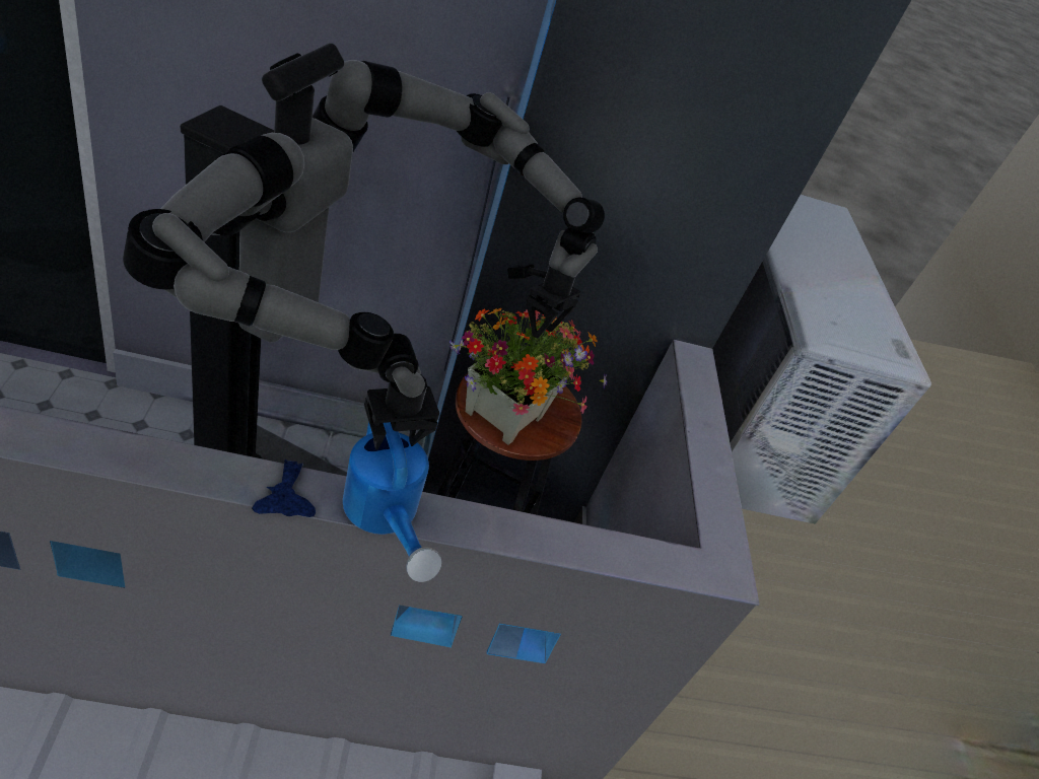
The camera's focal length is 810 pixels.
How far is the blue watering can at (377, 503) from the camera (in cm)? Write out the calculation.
Real size ≈ 13.3 cm
Edges: (344, 508), (419, 499)
Size in the image = √((419 - 344)² + (508 - 499)²) = 76 px
Distance from the camera = focal length · real size / size in the image = 810 · 13.3 / 76 = 141.8 cm
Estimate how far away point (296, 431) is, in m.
2.551
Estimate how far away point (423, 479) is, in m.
1.338
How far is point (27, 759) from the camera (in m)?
1.813
